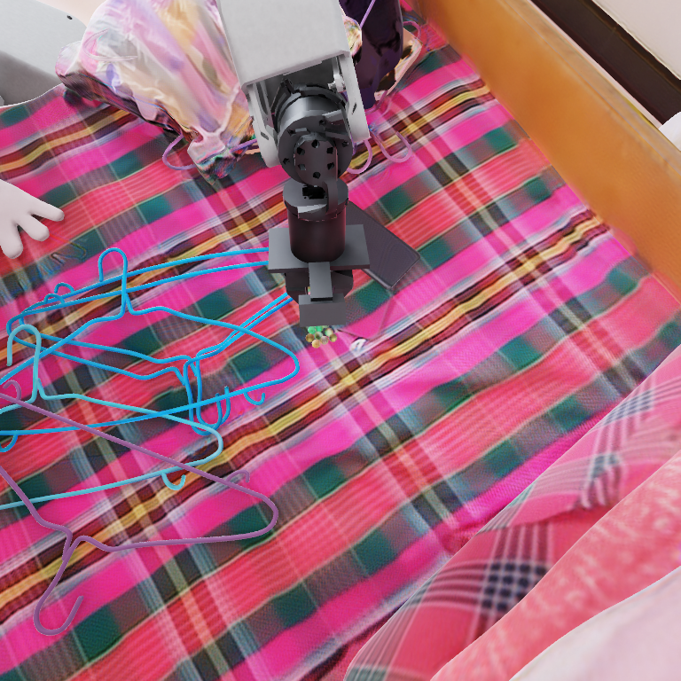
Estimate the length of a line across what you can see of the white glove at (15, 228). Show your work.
Actual size ≈ 9.7 cm
Opposite edges: (3, 253), (33, 196)
Apparent size = √((33 - 3)² + (253 - 196)²) = 64 px
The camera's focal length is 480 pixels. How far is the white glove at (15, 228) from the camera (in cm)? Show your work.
Depth = focal length × actual size / apparent size = 480 × 9.7 / 64 = 72.8 cm
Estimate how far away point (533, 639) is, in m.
0.320
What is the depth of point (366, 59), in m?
0.734
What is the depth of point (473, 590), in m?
0.446
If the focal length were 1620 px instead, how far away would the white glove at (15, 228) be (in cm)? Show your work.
Depth = focal length × actual size / apparent size = 1620 × 9.7 / 64 = 245.5 cm
